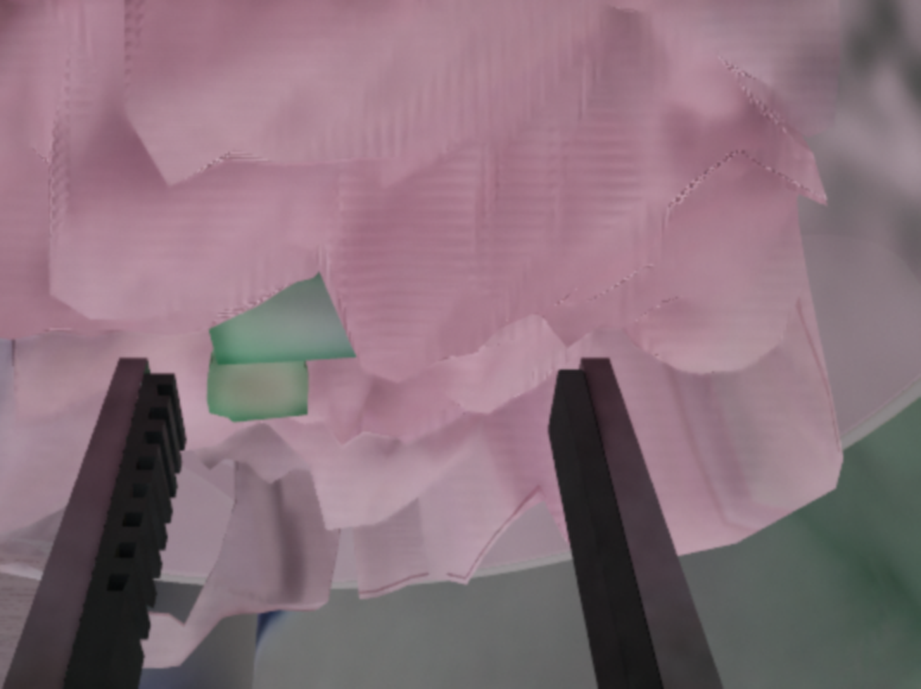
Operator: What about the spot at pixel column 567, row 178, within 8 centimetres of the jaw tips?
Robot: Yes.
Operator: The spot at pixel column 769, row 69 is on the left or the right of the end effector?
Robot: Right.
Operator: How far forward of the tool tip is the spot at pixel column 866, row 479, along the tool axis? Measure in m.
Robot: 0.046 metres.
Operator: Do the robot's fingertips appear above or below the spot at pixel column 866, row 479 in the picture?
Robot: Above.
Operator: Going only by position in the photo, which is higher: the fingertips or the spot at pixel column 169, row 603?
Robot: The fingertips.
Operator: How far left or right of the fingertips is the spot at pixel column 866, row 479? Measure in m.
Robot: Right 0.106 metres.
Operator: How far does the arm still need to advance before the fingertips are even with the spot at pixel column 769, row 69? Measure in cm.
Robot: 0.8 centimetres.
